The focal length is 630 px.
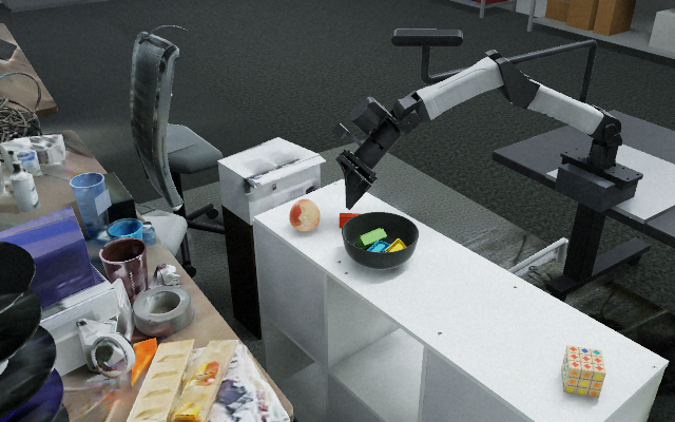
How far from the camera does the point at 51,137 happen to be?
2008 millimetres

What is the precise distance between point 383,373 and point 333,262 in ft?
1.035

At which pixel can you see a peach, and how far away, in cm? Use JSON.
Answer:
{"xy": [300, 212], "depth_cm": 145.4}

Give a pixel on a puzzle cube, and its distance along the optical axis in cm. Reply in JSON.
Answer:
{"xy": [582, 369], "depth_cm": 102.5}

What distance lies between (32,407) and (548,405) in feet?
2.563

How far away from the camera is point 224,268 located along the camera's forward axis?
2.583m

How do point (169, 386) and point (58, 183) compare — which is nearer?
point (169, 386)

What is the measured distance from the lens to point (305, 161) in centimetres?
200.2

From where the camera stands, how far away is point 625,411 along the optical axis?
1.076 m

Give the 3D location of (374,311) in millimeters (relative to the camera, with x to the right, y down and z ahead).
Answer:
(91, 244, 1535)

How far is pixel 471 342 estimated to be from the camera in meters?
1.164

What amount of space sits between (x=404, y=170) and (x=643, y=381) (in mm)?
2328

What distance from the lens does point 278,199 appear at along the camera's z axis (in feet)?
6.565

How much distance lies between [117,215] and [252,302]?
663mm

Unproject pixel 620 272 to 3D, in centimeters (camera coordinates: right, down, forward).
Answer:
(114.0, 24.8, 255.4)

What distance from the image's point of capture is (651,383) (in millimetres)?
1110

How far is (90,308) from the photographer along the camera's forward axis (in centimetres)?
117.0

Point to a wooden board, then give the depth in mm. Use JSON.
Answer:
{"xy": [212, 357], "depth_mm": 1198}

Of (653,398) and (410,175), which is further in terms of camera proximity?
(410,175)

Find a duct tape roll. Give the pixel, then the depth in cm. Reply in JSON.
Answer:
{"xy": [153, 328], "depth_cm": 127.3}
